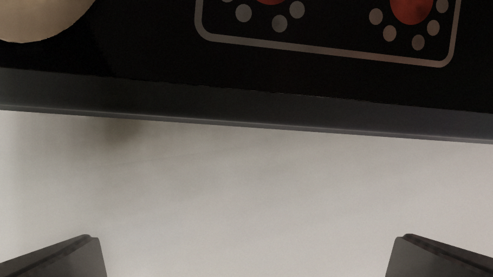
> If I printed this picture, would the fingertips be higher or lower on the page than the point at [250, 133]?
lower
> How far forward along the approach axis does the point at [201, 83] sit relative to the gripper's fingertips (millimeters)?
43mm
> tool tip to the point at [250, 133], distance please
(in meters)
0.045m
